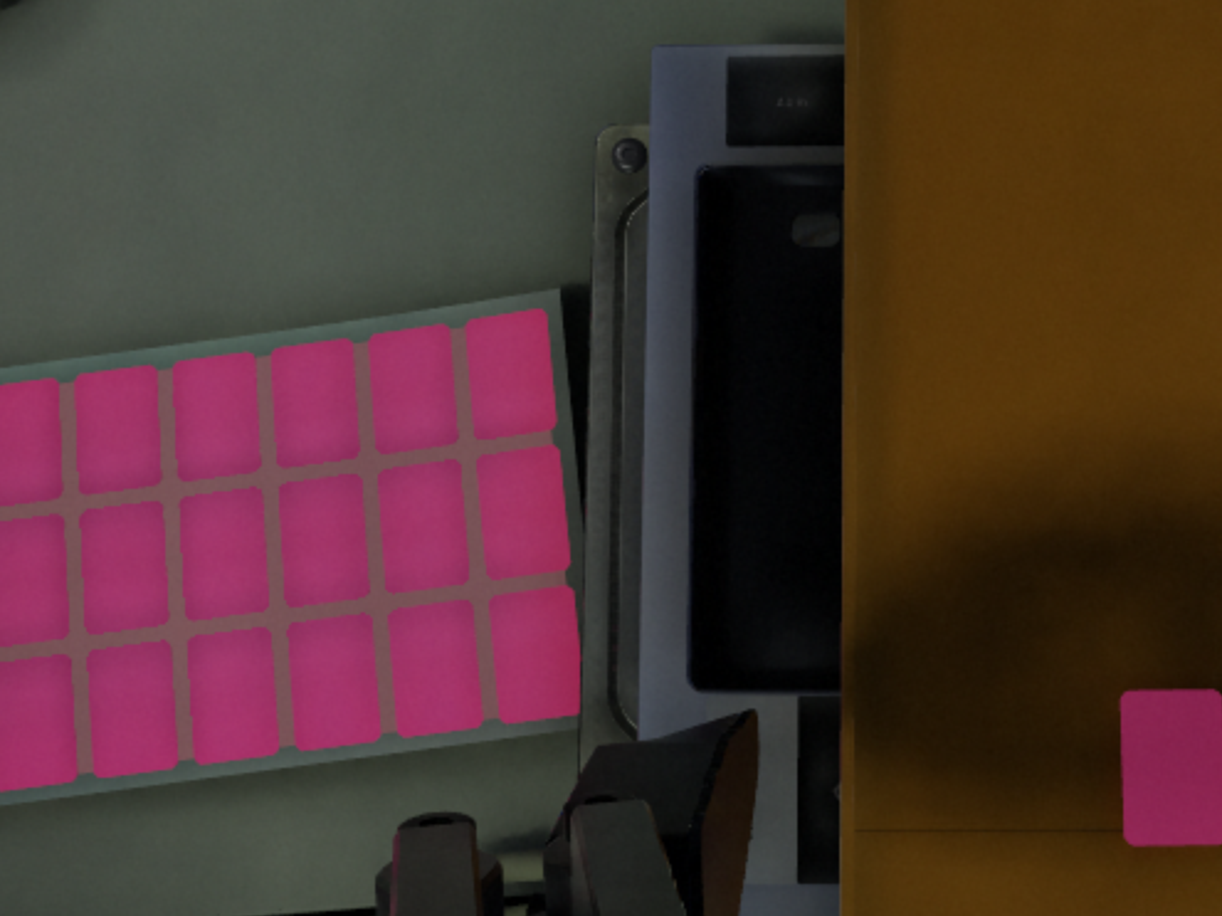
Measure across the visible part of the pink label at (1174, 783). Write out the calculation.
True size ≈ 1.9 cm
Opposite edges: (1171, 691), (1176, 844)
Apparent size = √((1176 − 1171)² + (844 − 691)²) = 153 px
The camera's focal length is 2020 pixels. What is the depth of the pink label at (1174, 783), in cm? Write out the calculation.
Depth = focal length × true size / apparent size = 2020 × 1.9 / 153 = 25.1 cm
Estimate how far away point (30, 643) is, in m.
0.300
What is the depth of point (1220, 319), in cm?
26.1
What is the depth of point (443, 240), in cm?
31.4
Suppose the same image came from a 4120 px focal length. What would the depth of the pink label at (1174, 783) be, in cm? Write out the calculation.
Depth = focal length × true size / apparent size = 4120 × 1.9 / 153 = 51.2 cm
